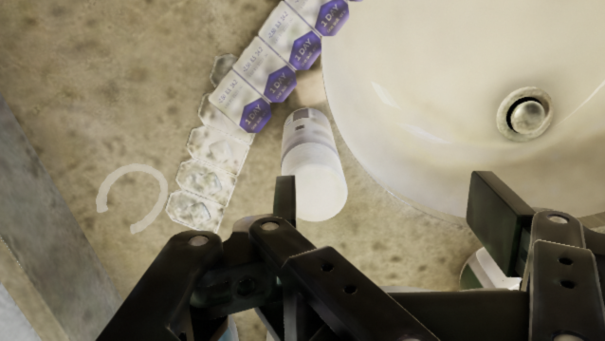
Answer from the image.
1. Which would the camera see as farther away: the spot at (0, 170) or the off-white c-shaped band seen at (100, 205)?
off-white c-shaped band seen at (100, 205)
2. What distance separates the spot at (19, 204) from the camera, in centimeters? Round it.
31
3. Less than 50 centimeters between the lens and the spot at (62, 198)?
yes
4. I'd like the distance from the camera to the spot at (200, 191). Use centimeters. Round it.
36
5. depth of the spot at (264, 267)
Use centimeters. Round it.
12
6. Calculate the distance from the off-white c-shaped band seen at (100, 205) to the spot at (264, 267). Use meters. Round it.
0.28
